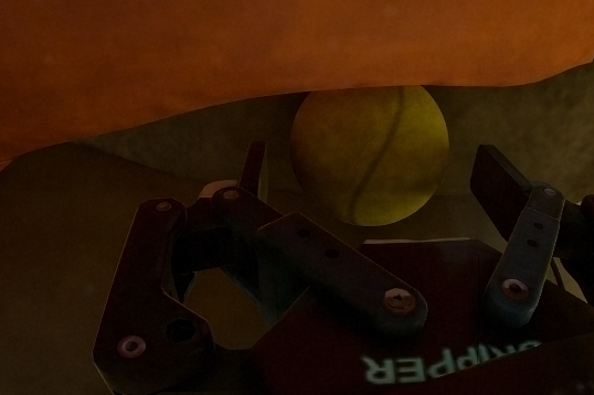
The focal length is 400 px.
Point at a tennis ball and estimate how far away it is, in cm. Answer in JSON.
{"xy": [383, 161], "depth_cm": 13.1}
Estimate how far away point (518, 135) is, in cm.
16.8
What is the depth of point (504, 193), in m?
0.13
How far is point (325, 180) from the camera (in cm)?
14.0
